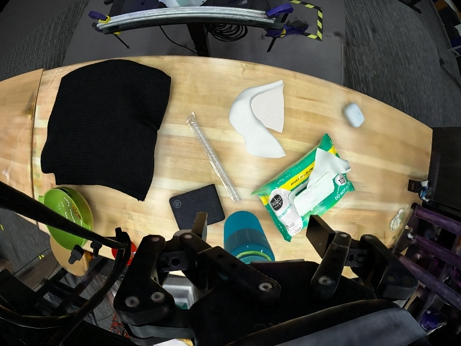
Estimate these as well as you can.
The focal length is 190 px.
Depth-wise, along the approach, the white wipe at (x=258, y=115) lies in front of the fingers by 30 cm.
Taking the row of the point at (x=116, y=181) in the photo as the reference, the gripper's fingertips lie below it.
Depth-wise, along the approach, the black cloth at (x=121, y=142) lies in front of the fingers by 26 cm.
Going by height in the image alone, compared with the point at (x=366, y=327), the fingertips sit higher.
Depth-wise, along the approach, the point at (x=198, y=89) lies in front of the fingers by 31 cm.
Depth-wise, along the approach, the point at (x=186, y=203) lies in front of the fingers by 27 cm.
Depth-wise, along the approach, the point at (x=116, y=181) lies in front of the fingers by 24 cm.
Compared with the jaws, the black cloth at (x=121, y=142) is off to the left.
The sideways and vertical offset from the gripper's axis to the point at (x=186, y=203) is 12 cm left and 9 cm down.
